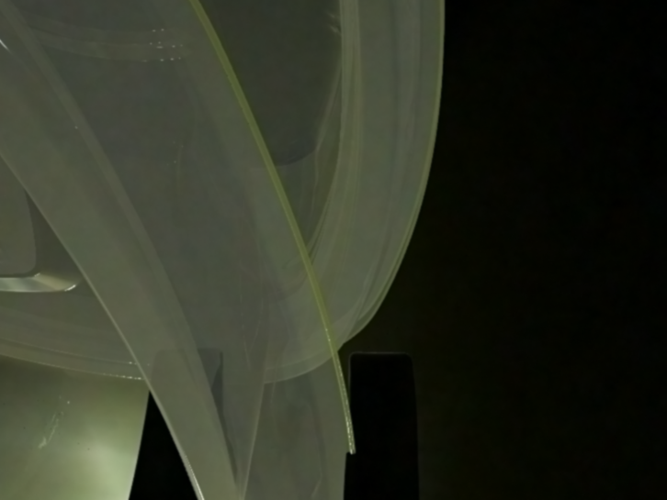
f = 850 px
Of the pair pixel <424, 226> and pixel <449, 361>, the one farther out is pixel <449, 361>.
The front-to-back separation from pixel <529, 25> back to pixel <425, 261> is 57 millimeters.
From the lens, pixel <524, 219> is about 224 millimeters away.
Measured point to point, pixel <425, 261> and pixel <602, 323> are 54 millimeters apart.
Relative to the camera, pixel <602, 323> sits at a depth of 243 millimeters.
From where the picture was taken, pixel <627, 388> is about 260 millimeters away.
